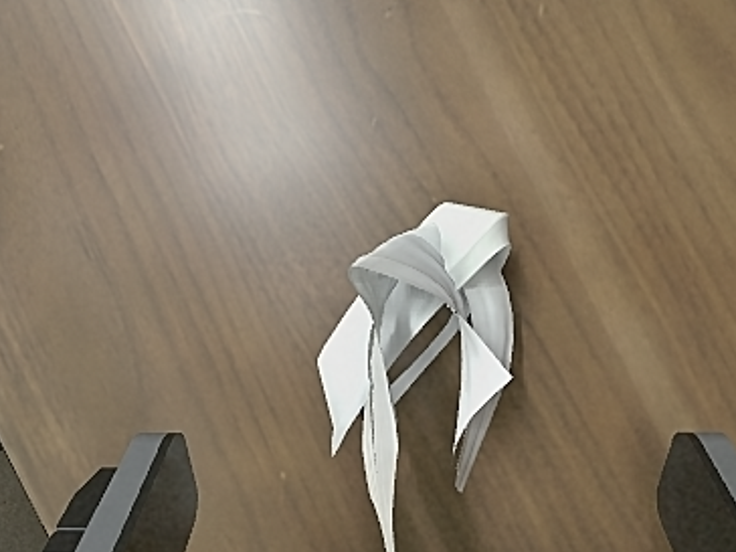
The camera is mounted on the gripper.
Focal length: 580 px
Looking through the camera, the spot at pixel (x=253, y=35) is about 205 millimeters away.
The distance between the camera and the spot at pixel (x=227, y=342) comes out to 216 millimeters.
The distance between the lens and the white tissue at (x=445, y=239) is 175 millimeters.
The z-distance from the camera to the spot at pixel (x=648, y=401) is 211 millimeters.
The scene depth at the spot at pixel (x=373, y=7) is 202 millimeters.
